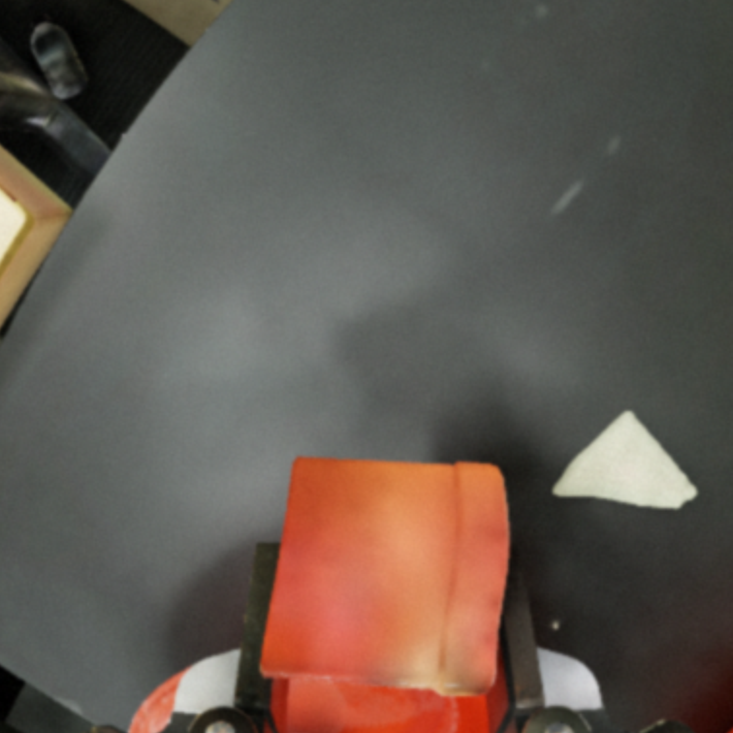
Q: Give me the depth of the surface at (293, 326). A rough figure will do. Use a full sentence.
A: The distance between the lens and the surface at (293, 326) is 18 cm.
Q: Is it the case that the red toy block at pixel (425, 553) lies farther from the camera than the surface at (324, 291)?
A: no
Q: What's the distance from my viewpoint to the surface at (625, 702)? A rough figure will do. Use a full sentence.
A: The picture puts the surface at (625, 702) at a depth of 23 cm.
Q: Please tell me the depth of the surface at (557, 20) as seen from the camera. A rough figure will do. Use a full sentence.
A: The distance from the camera to the surface at (557, 20) comes out to 15 cm.
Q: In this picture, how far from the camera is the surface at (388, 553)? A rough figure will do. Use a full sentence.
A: In camera coordinates, the surface at (388, 553) has a depth of 11 cm.
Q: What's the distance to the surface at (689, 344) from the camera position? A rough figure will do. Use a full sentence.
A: Looking through the camera, the surface at (689, 344) is about 18 cm away.
